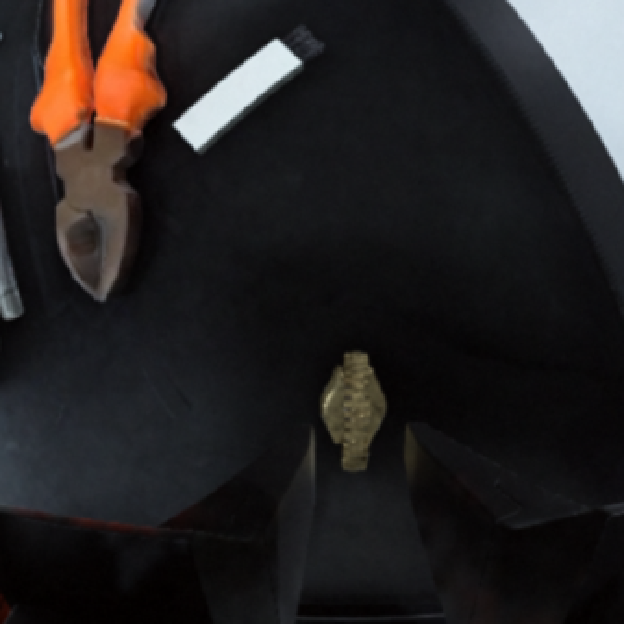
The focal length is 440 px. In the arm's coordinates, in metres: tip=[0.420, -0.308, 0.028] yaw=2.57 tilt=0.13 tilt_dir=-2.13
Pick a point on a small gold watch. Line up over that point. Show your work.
Small gold watch: at (349, 402)
Going straight down, the gripper lands at: (358, 433)
Error right in the picture ≈ -0.003 m
Error up in the picture ≈ 0.008 m
Picture right, in the arm's axes = (cos(yaw), sin(yaw)) = (cos(2.57), sin(2.57)) = (-0.841, 0.541)
Picture up, in the arm's axes = (-sin(yaw), cos(yaw)) = (-0.541, -0.841)
Move = error right × picture right + error up × picture up = -0.003 × (-0.841, 0.541) + 0.008 × (-0.541, -0.841) = (-0.002, -0.008) m
Target = tip + move = (0.420, -0.308) + (-0.002, -0.008) = (0.418, -0.316) m
Distance to move = √((-0.002)² + (-0.008)²) = 0.008 m
Lined up before the move (within 0.02 m)? 0.008 < 0.02, so yes
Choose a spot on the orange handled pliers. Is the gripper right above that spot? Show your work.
Orange handled pliers: at (102, 189)
Going straight down, the gripper lands at: (358, 433)
Error right in the picture ≈ -0.076 m
Error up in the picture ≈ 0.070 m
Picture right, in the arm's axes = (cos(yaw), sin(yaw)) = (cos(2.57), sin(2.57)) = (-0.841, 0.541)
Picture up, in the arm's axes = (-sin(yaw), cos(yaw)) = (-0.541, -0.841)
Move = error right × picture right + error up × picture up = -0.076 × (-0.841, 0.541) + 0.070 × (-0.541, -0.841) = (0.026, -0.100) m
Target = tip + move = (0.420, -0.308) + (0.026, -0.100) = (0.446, -0.408) m
Distance to move = √(0.026² + (-0.100)²) = 0.103 m
Lined up (within 0.02 m)? 0.103 ≥ 0.02, so no
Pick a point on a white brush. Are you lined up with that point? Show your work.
White brush: at (224, 99)
Going straight down, the gripper lands at: (358, 433)
Error right in the picture ≈ -0.038 m
Error up in the picture ≈ 0.097 m
Picture right, in the arm's axes = (cos(yaw), sin(yaw)) = (cos(2.57), sin(2.57)) = (-0.841, 0.541)
Picture up, in the arm's axes = (-sin(yaw), cos(yaw)) = (-0.541, -0.841)
Move = error right × picture right + error up × picture up = -0.038 × (-0.841, 0.541) + 0.097 × (-0.541, -0.841) = (-0.021, -0.102) m
Target = tip + move = (0.420, -0.308) + (-0.021, -0.102) = (0.399, -0.410) m
Distance to move = √((-0.021)² + (-0.102)²) = 0.104 m
Lined up (within 0.02 m)? 0.104 ≥ 0.02, so no
